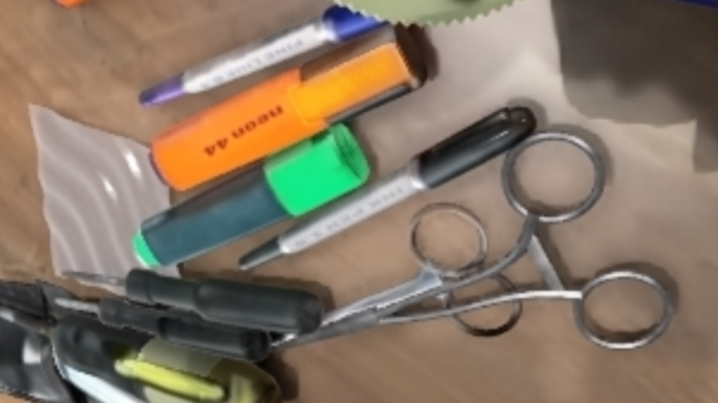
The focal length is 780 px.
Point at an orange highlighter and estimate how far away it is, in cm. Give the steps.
Location: (351, 89)
Edge pixels: (272, 78), (299, 140)
Size in the image = sqrt((299 - 272)^2 + (140 - 78)^2) = 68 px
Actual size: about 2.3 cm
Distance = focal length * actual size / size in the image = 780 * 2.3 / 68 = 26.4 cm
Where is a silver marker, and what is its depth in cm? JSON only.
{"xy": [342, 215], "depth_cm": 27.0}
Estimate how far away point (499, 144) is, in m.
0.242
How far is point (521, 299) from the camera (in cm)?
26.2
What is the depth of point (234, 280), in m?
0.300
